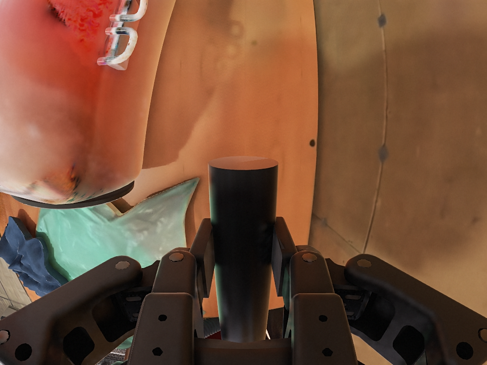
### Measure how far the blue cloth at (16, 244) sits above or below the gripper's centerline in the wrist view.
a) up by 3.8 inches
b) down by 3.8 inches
b

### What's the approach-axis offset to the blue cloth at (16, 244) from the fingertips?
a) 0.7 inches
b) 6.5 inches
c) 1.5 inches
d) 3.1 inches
d

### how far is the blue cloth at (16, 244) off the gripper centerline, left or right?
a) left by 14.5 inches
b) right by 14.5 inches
a

